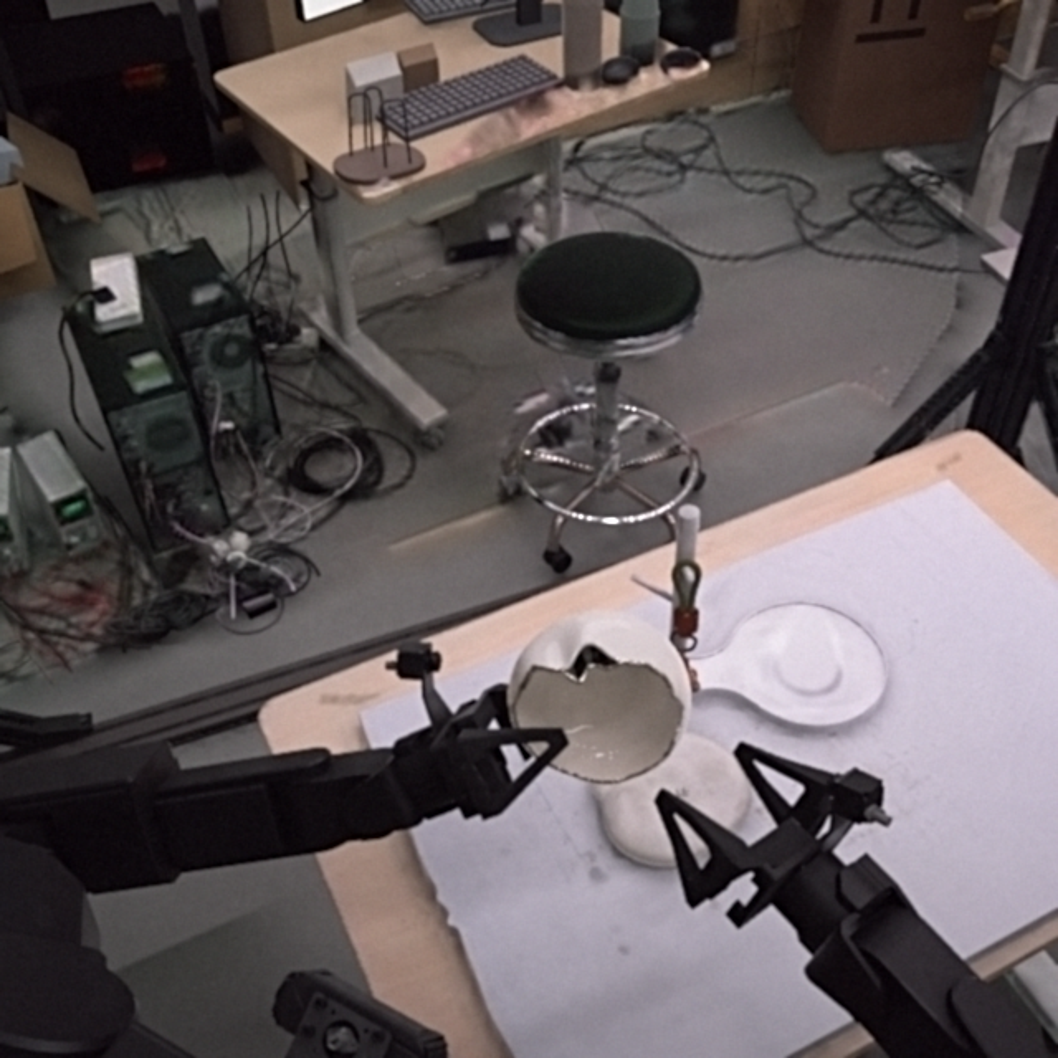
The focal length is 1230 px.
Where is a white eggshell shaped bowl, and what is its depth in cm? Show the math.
Position in the image: (624, 675)
Edges: (545, 628), (659, 764)
Size in the image = sqrt((659 - 545)^2 + (764 - 628)^2) = 177 px
Real size: about 13.8 cm
Depth = focal length * real size / size in the image = 1230 * 13.8 / 177 = 95.9 cm
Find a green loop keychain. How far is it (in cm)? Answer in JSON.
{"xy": [685, 614], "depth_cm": 120.9}
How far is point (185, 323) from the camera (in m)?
2.350
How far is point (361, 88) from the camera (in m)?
2.211
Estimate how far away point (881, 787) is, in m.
0.798
